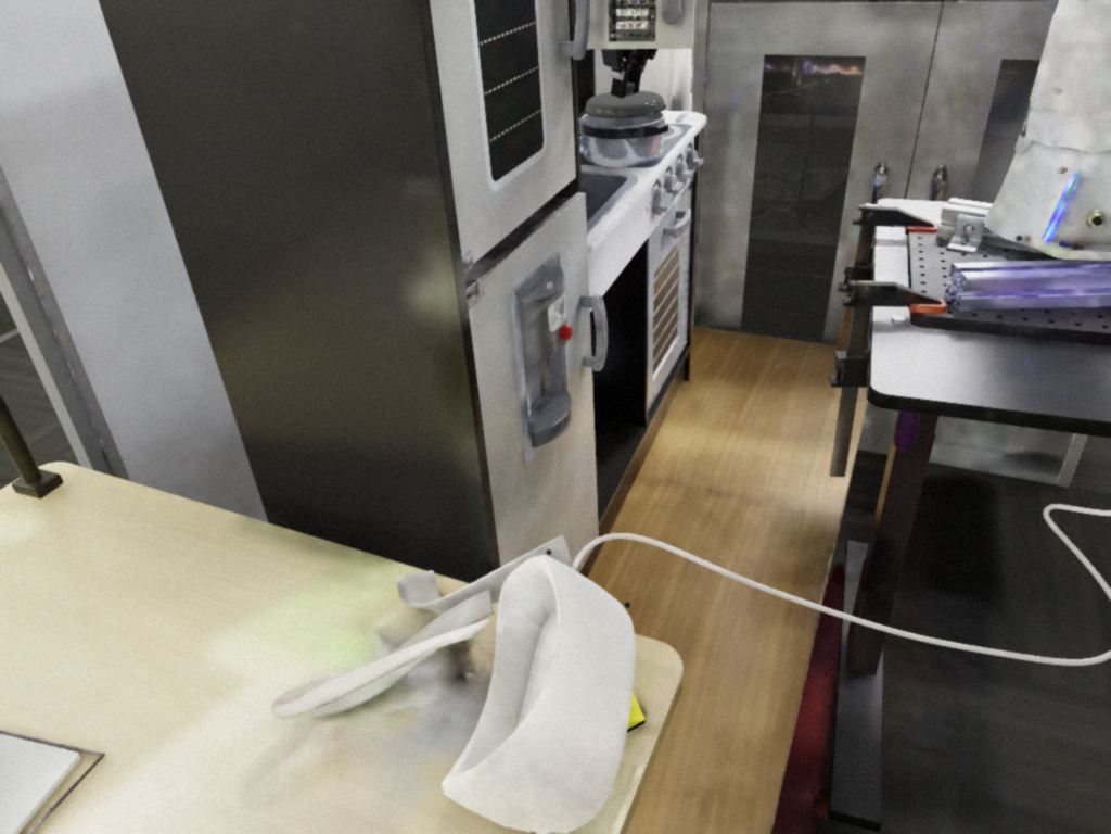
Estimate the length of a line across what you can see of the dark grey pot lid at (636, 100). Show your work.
Real size ≈ 11.0 cm
Endpoints: (588, 100), (663, 100)
Size in the image = 663 - 588 = 75 px
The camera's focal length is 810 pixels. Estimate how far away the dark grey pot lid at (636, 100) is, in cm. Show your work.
Distance from the camera = focal length · real size / size in the image = 810 · 11.0 / 75 = 118.8 cm
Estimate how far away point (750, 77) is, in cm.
165.5
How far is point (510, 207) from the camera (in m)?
0.745
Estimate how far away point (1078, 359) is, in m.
0.827
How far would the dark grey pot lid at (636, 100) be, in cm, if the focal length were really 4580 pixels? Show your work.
Distance from the camera = focal length · real size / size in the image = 4580 · 11.0 / 75 = 671.7 cm
